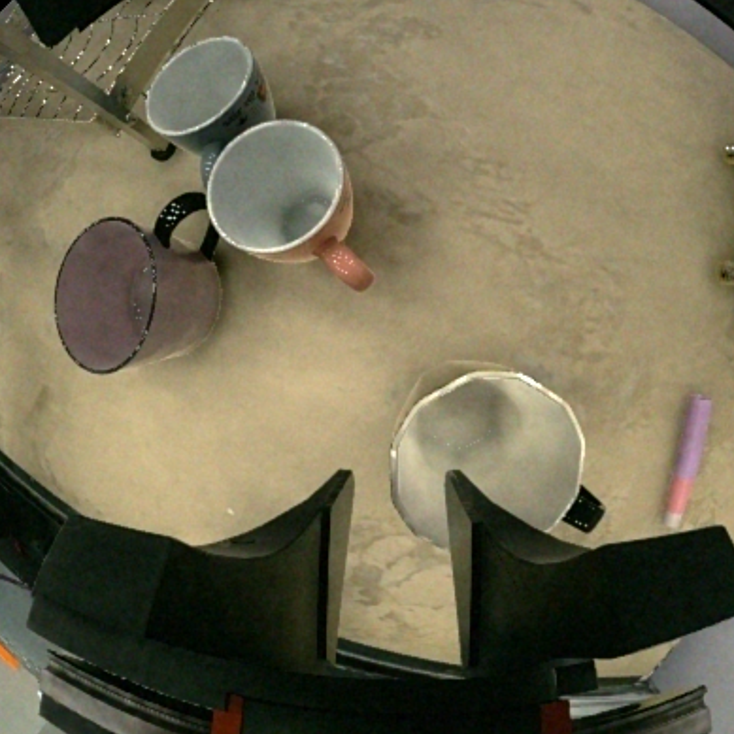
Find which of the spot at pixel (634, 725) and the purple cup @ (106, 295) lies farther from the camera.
The purple cup @ (106, 295)
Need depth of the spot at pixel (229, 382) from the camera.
Roughly 27.1 centimetres
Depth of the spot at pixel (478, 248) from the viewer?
Roughly 24.2 centimetres
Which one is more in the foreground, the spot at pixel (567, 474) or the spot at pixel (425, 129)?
The spot at pixel (567, 474)
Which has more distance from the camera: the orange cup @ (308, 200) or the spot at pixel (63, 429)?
The spot at pixel (63, 429)
